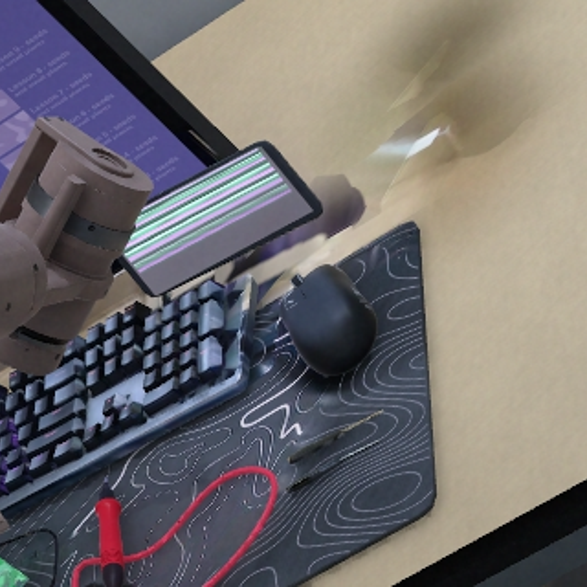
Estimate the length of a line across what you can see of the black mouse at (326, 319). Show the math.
Actual size ~ 6.1 cm
Opposite edges: (293, 346), (359, 293)
Apparent size = sqrt((359 - 293)**2 + (346 - 293)**2) = 85 px
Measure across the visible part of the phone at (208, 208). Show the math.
Actual size ~ 7.0 cm
Opposite edges: (192, 176), (234, 260)
Apparent size = sqrt((234 - 192)**2 + (260 - 176)**2) = 94 px
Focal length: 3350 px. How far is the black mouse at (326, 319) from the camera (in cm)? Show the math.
Distance = focal length * actual size / apparent size = 3350 * 6.1 / 85 = 240.4 cm
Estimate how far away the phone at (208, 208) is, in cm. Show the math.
Distance = focal length * actual size / apparent size = 3350 * 7.0 / 94 = 249.5 cm
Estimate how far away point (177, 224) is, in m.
2.524
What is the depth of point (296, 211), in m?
2.487
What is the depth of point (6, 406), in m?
2.593
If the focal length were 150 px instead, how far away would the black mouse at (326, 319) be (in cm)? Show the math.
Distance = focal length * actual size / apparent size = 150 * 6.1 / 85 = 10.8 cm
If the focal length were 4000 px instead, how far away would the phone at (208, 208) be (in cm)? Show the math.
Distance = focal length * actual size / apparent size = 4000 * 7.0 / 94 = 297.9 cm
